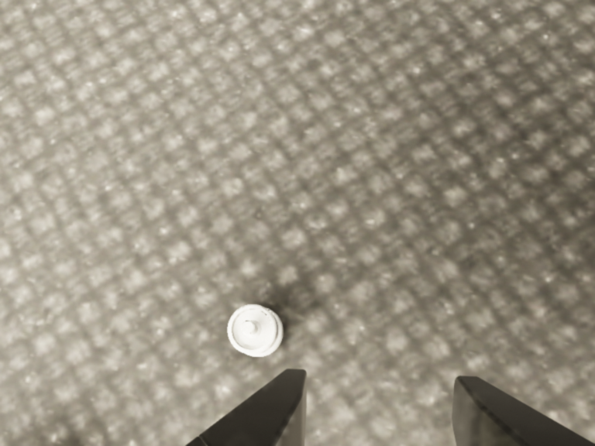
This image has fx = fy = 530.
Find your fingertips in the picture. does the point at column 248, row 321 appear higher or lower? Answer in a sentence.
In the picture, the point at column 248, row 321 appears higher than the fingertips.
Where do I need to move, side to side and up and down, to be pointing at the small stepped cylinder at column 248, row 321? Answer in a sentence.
I'd say 1.2 inches left and 0.1 inches up.
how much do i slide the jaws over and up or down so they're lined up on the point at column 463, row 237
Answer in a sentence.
Move the gripper 1.2 inches right and 0.7 inches up.
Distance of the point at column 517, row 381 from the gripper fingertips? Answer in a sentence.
It measures 2.6 inches.
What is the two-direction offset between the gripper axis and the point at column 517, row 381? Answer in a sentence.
To line the gripper up with the point at column 517, row 381 in its own frame, it should move 1.7 inches right and 0.8 inches down.
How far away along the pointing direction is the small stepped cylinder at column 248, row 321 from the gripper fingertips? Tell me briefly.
Approx. 1.3 inches.
